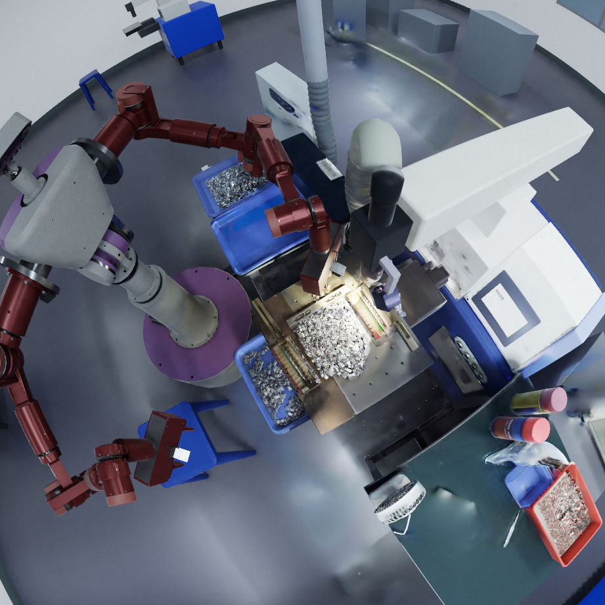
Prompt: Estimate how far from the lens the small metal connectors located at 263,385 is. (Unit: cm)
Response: About 84.6 centimeters from the camera.

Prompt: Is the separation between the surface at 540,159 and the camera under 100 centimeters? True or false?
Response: True

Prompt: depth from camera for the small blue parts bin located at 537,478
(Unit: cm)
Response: That's 64.9 centimeters.

